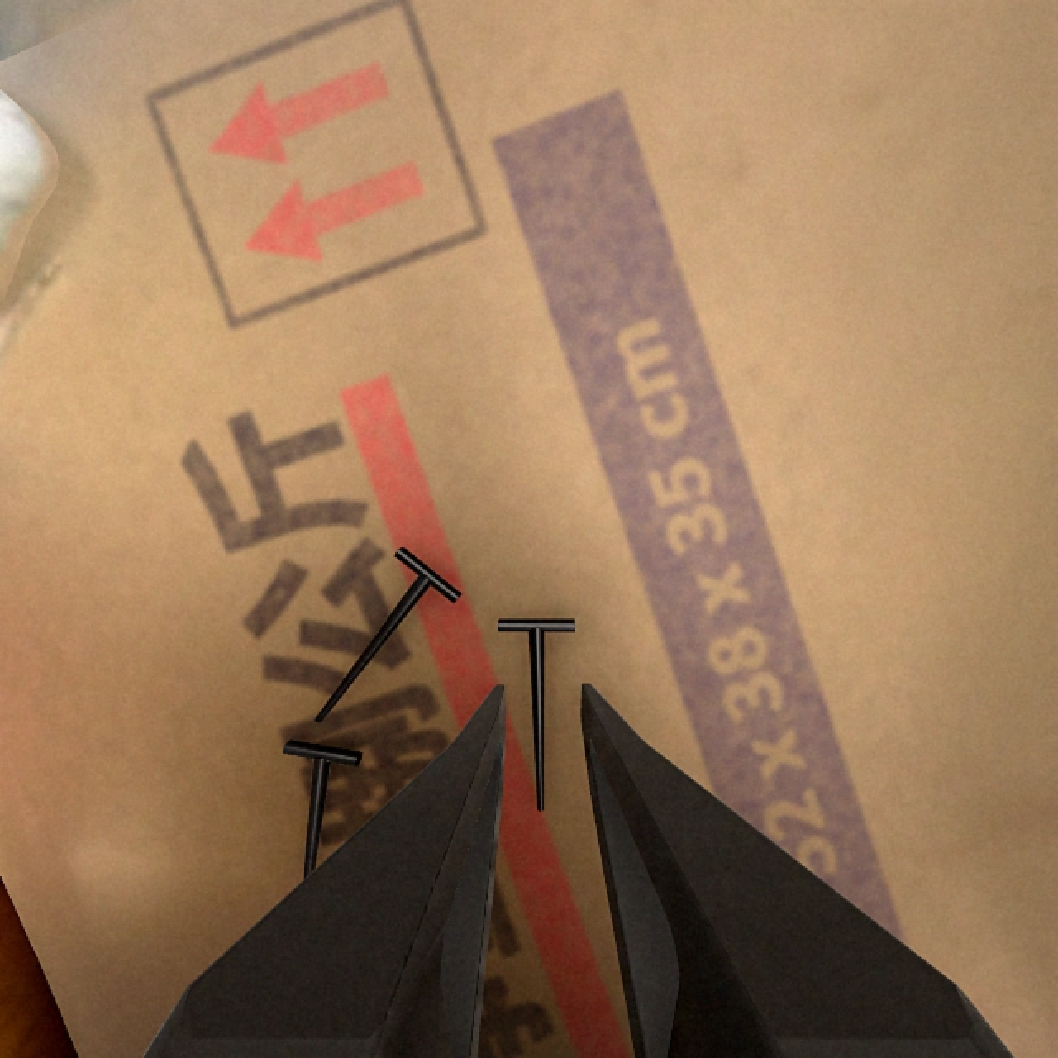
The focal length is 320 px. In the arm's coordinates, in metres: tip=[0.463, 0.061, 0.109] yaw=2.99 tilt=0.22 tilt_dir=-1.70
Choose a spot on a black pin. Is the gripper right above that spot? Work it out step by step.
Black pin: at (394, 620)
Going straight down, the gripper lands at: (542, 676)
Gap right in the picture: about -0.054 m
Gap up in the picture: about 0.021 m
Picture right, in the arm's axes = (cos(yaw), sin(yaw)) = (cos(2.99), sin(2.99)) = (-0.989, 0.151)
Picture up, in the arm's axes = (-sin(yaw), cos(yaw)) = (-0.151, -0.989)
Move = gap right * picture right + gap up * picture up = -0.054 * (-0.989, 0.151) + 0.021 * (-0.151, -0.989) = (0.050, -0.029) m
Target = tip + move = (0.463, 0.061) + (0.050, -0.029) = (0.513, 0.032) m
Length of the move = sqrt(0.050^2 + (-0.029)^2) = 0.058 m
Lined up (within 0.02 m)? 0.058 >= 0.02, so no
